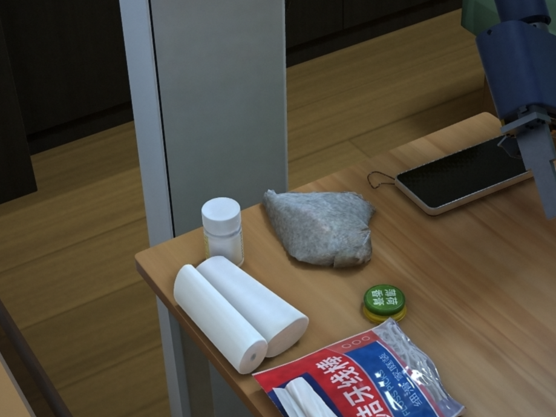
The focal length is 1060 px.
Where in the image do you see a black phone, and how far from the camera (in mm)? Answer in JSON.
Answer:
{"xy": [432, 191], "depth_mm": 1149}

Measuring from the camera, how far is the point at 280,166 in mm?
1373

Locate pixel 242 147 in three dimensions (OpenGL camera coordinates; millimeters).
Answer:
(-45, 76, -1327)

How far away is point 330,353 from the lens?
3.114ft

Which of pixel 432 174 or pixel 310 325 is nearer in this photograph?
pixel 310 325

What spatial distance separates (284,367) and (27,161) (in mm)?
1584

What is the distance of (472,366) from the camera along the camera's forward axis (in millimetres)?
961

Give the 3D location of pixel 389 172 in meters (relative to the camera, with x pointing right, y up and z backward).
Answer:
(0.126, 0.040, -1.200)

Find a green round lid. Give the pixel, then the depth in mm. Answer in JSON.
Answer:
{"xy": [381, 305], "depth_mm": 1011}

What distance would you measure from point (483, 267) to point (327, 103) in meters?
1.680

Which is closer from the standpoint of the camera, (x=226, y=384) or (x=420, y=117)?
(x=226, y=384)

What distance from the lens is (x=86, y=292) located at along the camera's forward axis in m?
2.176

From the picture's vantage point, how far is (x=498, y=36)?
96.4cm

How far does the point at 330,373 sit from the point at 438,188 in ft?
1.017

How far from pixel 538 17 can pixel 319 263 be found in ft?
1.053

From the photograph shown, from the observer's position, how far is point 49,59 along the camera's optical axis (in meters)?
2.444

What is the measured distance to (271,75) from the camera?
4.214 ft

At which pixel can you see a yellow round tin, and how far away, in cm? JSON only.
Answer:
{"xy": [401, 316], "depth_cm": 100.9}

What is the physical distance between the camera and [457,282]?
1050mm

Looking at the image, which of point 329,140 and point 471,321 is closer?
point 471,321

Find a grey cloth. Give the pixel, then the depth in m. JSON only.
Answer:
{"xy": [334, 232], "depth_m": 1.073}
